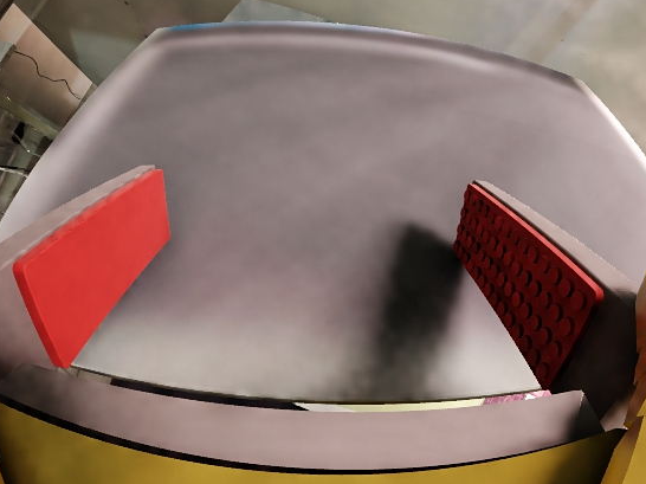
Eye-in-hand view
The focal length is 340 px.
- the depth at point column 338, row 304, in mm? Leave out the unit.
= 89
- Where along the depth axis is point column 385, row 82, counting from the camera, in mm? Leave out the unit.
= 163
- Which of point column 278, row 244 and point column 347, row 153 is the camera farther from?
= point column 347, row 153
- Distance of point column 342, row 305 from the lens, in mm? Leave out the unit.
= 89
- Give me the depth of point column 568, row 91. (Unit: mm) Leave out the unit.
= 200
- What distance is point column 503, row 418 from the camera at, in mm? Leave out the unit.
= 22
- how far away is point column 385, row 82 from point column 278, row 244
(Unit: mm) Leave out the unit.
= 114
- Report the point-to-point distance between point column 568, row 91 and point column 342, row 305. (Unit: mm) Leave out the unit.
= 252
